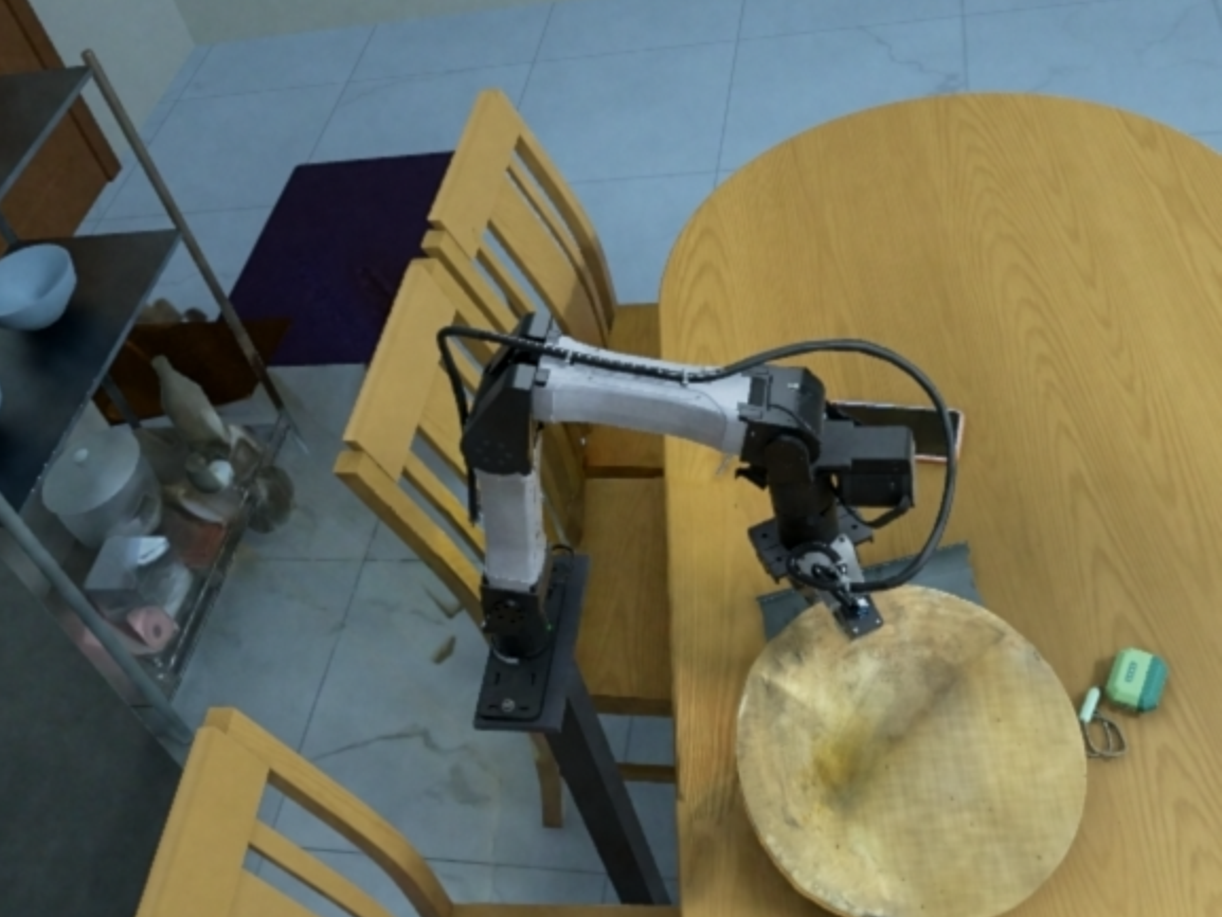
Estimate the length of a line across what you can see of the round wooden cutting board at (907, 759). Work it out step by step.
True size ≈ 30.6 cm
Endpoints: (741, 793), (1079, 726)
Size in pixels = √((1079 - 741)² + (793 - 726)²) = 345 px
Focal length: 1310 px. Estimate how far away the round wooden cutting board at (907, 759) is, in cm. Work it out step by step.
Depth = focal length × true size / size in pixels = 1310 × 30.6 / 345 = 116.2 cm
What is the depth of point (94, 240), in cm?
250.9
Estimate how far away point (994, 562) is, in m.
1.40
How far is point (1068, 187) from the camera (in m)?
1.79
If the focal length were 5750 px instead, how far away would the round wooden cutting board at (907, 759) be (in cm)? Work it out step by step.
Depth = focal length × true size / size in pixels = 5750 × 30.6 / 345 = 510.0 cm
